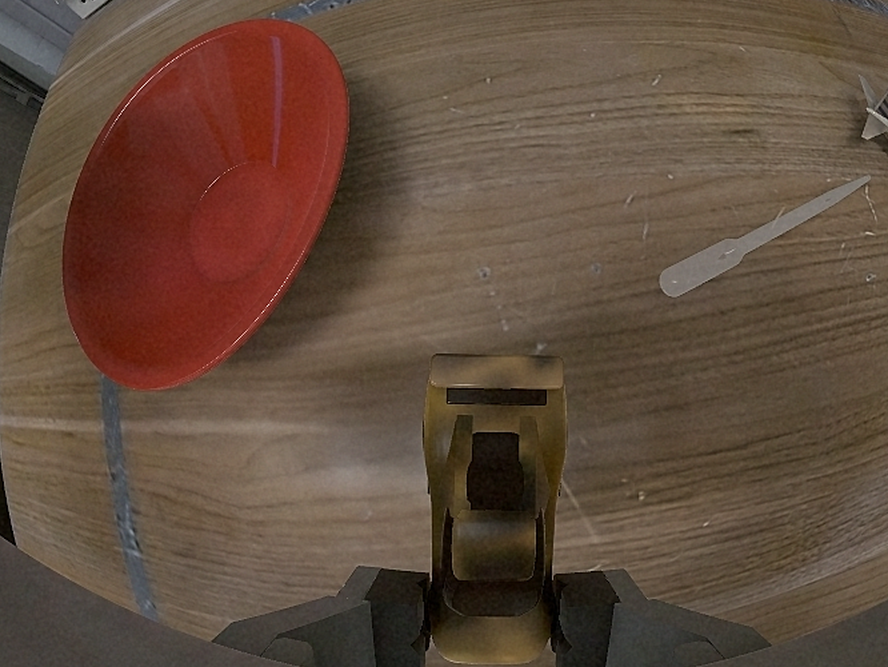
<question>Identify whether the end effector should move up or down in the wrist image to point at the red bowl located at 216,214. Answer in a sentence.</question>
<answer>For pointing at the red bowl located at 216,214, the required shift in the wrist image is up.</answer>
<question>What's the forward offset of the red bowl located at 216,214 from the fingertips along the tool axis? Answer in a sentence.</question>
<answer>Projected onto the approach axis, the distance from the fingertips to the red bowl located at 216,214 comes to 3.6 inches.</answer>
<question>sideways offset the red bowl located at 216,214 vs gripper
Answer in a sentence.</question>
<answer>The left-right offset of the red bowl located at 216,214 with respect to the end effector is 5.4 inches to the left.</answer>
